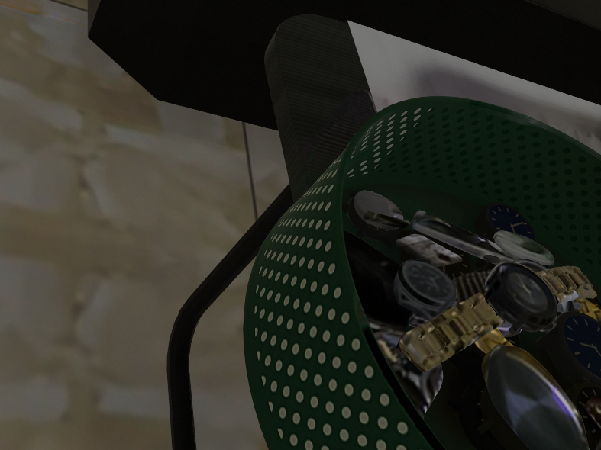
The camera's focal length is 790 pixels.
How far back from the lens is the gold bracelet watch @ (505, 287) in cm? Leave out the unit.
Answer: 31.8
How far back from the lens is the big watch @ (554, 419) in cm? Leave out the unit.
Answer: 28.6
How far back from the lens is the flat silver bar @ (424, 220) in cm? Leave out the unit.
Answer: 35.0
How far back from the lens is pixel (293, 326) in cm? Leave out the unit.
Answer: 25.8
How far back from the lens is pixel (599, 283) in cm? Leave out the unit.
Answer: 40.7
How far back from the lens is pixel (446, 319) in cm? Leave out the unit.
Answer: 29.8
